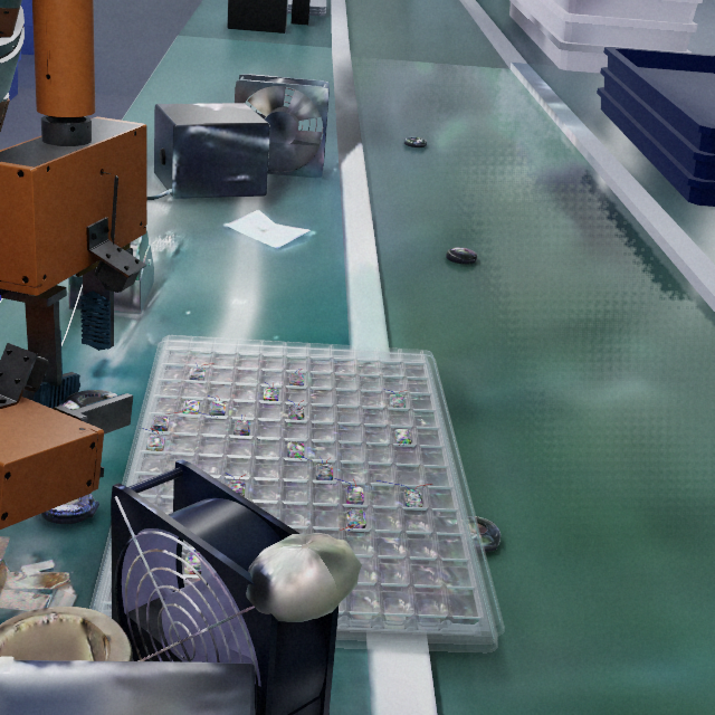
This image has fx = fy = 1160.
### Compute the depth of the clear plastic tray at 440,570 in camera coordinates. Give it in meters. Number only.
0.889

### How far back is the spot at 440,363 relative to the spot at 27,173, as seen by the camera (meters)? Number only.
0.588

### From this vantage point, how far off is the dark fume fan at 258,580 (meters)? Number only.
0.637

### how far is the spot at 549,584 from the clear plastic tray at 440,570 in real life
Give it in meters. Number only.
0.117

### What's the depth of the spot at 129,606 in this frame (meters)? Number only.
0.763

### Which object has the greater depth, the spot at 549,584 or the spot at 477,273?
spot at 477,273

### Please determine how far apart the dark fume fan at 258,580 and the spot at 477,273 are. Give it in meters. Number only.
1.034

